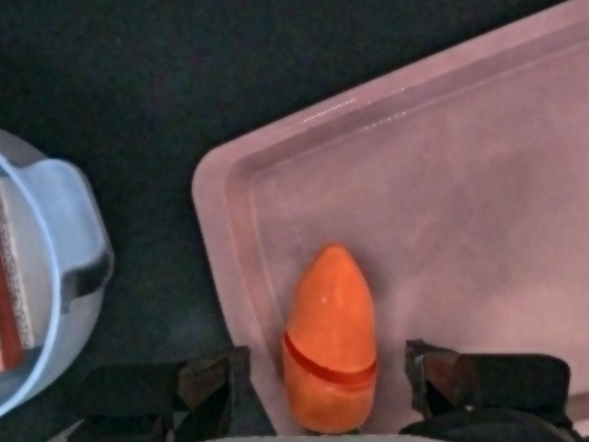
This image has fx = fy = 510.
Q1. Which of these two is further from the camera: point (538, 387), point (576, 325)? Reply in plain English.
A1. That would be point (576, 325).

Q2. Which has the larger depth value, the orange toy food near (321, 391) or point (134, 125)? Reply in plain English.
A2. Point (134, 125) sits farther back.

Q3. Along the viewing direction, how far away is point (273, 3)? In centimeters, please. Reply in plain English.
A3. Depth: 20.9 centimeters.

Q4. How far are point (538, 387) and the orange toy food near (321, 391) from each other? In centimeters, please. Reply in plain English.
A4. Looks like 7.7 centimeters.

Q5. Point (134, 125) to point (336, 59), how far? In centimeters, please. Reply in plain English.
A5. Estimated: 9.2 centimeters.

Q6. Which has the lower depth value, point (18, 271) or point (51, 322)? Reply in plain English.
A6. Point (51, 322) sits closer.

Q7. How long would a straight line from point (51, 322) to point (273, 3) be? In centimeters, please. Reply in plain English.
A7. I get 14.5 centimeters.

Q8. Estimate the distance between the camera and point (336, 59). In centimeters, please. Reply in plain English.
A8. Around 20.4 centimeters.

